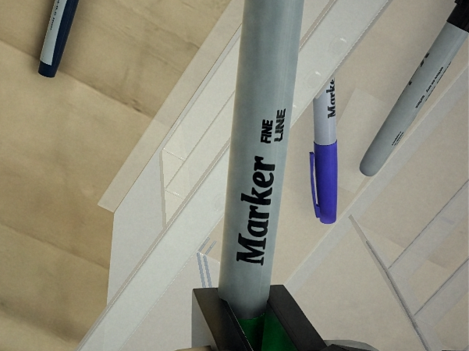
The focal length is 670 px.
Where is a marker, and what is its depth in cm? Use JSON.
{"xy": [264, 128], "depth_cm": 13.2}
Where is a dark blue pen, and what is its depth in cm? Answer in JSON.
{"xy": [55, 44], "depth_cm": 30.5}
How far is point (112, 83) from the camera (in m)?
0.327
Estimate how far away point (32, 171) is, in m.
0.345
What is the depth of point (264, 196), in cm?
14.0
